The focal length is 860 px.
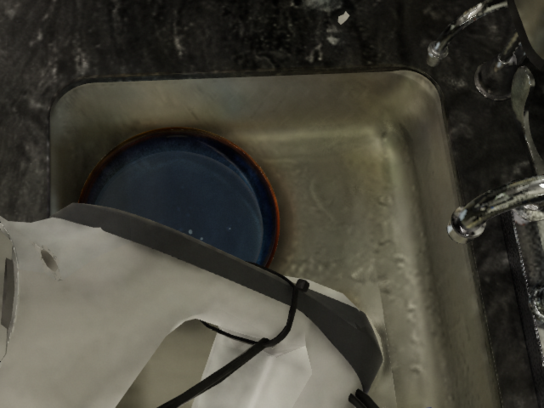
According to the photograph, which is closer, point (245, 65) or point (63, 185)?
point (245, 65)

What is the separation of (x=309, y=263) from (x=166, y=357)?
18.8cm

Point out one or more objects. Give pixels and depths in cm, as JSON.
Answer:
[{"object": "faucet handle", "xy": [520, 97], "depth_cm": 79.1}]

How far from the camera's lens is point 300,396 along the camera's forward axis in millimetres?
480

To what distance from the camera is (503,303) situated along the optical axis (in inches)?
31.72

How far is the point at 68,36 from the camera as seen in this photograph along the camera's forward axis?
34.31 inches

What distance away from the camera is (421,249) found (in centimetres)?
95.4

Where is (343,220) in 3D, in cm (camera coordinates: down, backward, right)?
(1.9, -98.1, 8.2)

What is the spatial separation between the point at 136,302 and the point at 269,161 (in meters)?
0.655

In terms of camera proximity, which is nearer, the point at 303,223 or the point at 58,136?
the point at 58,136

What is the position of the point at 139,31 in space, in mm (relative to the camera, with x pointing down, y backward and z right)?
(-176, -881, -135)

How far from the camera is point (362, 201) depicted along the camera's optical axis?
99.0cm

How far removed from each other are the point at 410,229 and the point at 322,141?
0.145 meters

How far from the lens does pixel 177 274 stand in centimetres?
37.9

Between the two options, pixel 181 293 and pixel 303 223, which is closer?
pixel 181 293

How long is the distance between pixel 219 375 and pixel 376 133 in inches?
23.54

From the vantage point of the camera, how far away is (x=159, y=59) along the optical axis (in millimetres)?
871

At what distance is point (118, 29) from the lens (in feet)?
2.886
